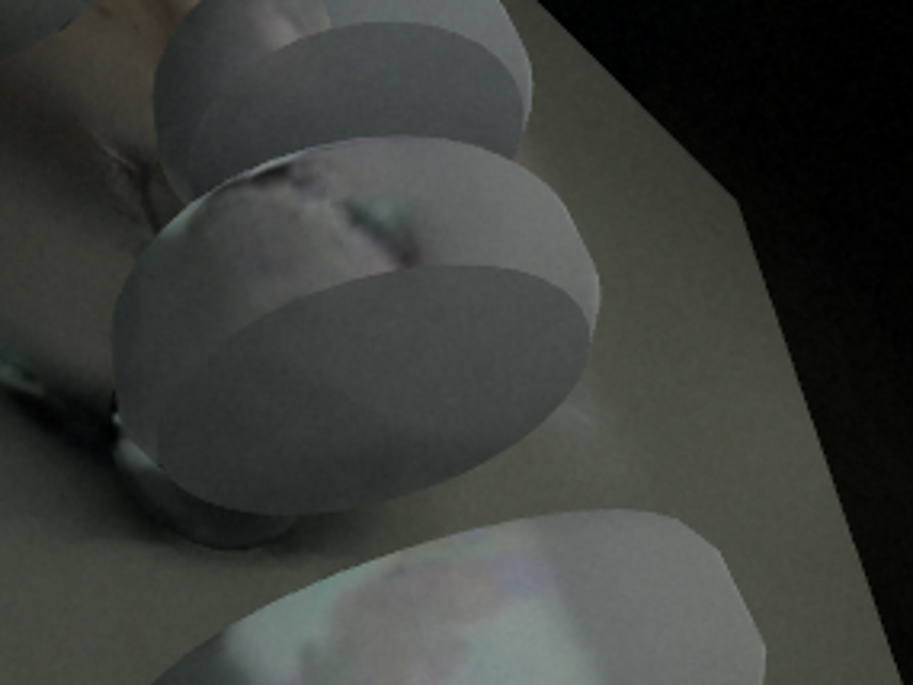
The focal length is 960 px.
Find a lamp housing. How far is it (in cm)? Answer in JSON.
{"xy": [405, 264], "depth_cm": 21.3}
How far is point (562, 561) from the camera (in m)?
0.162
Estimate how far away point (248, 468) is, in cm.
24.6
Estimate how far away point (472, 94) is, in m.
0.322
